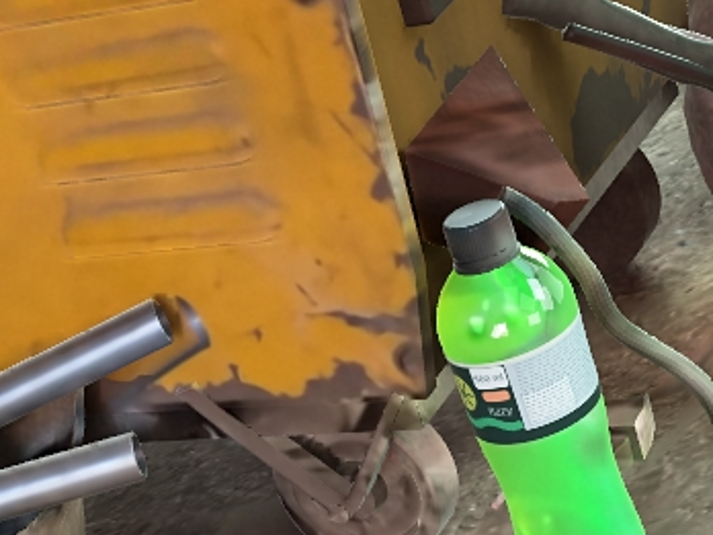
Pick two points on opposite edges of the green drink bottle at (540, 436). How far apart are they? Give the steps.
Real size ~ 6.1 cm
Opposite edges: (485, 455), (606, 414)
Size in the image = sqrt((606 - 485)**2 + (455 - 414)**2) = 128 px
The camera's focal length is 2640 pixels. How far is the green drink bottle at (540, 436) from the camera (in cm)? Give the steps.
Depth = focal length * real size / size in the image = 2640 * 6.1 / 128 = 125.8 cm
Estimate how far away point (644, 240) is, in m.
1.612
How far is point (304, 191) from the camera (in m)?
1.288
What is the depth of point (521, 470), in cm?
128.3
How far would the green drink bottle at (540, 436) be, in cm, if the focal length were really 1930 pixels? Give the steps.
Depth = focal length * real size / size in the image = 1930 * 6.1 / 128 = 92.0 cm
